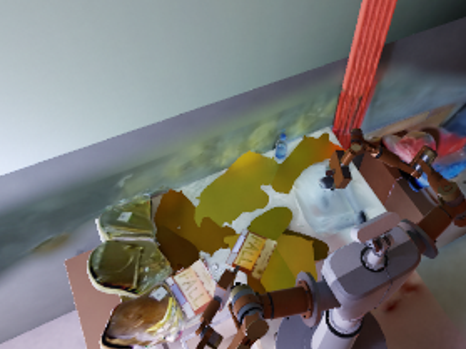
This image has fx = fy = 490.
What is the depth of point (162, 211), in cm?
215.5
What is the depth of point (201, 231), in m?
2.164
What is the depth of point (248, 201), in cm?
227.6
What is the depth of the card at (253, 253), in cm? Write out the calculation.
Real size: about 15.4 cm
Edge pixels: (235, 245), (268, 261)
Apparent size = sqrt((268 - 235)^2 + (261 - 245)^2) = 37 px
Distance = focal length * real size / apparent size = 490 * 15.4 / 37 = 203.9 cm
